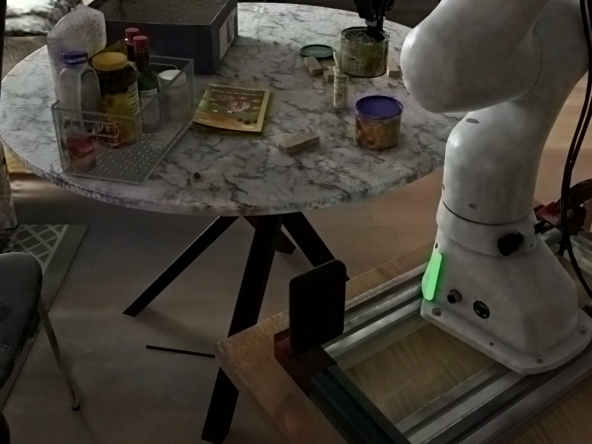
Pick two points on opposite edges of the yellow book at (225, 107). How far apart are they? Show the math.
Real span ≈ 13.2 cm
Endpoints: (198, 105), (266, 112)
Span in pixels = √((266 − 198)² + (112 − 105)²) = 68 px
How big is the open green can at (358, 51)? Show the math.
Real span ≈ 8.2 cm
Endpoints: (339, 51), (388, 53)
Span in pixels = √((388 − 339)² + (53 − 51)²) = 49 px
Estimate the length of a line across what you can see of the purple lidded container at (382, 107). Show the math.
Real span ≈ 8.8 cm
Endpoints: (355, 107), (402, 107)
Span in pixels = 402 − 355 = 47 px
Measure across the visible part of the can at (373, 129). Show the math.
Real span ≈ 8.3 cm
Endpoints: (355, 128), (400, 132)
Span in pixels = √((400 − 355)² + (132 − 128)²) = 45 px
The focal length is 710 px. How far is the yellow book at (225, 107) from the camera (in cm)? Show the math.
Distance = focal length × real span ÷ span in pixels = 710 × 13.2 ÷ 68 = 137.8 cm
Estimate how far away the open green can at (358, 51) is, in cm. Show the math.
Distance = focal length × real span ÷ span in pixels = 710 × 8.2 ÷ 49 = 118.8 cm
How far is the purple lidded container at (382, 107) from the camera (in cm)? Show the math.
Distance = focal length × real span ÷ span in pixels = 710 × 8.8 ÷ 47 = 132.9 cm
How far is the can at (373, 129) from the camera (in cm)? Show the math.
Distance = focal length × real span ÷ span in pixels = 710 × 8.3 ÷ 45 = 131.0 cm
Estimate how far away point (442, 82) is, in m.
0.709
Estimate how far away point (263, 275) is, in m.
1.659
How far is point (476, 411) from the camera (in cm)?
77.7
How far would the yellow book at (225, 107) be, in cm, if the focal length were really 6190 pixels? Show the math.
Distance = focal length × real span ÷ span in pixels = 6190 × 13.2 ÷ 68 = 1201.6 cm
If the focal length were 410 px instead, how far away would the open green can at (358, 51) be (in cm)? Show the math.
Distance = focal length × real span ÷ span in pixels = 410 × 8.2 ÷ 49 = 68.6 cm
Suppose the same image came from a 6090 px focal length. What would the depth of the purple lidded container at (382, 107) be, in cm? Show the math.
Distance = focal length × real span ÷ span in pixels = 6090 × 8.8 ÷ 47 = 1140.3 cm
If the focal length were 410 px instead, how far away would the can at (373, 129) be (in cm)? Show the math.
Distance = focal length × real span ÷ span in pixels = 410 × 8.3 ÷ 45 = 75.6 cm
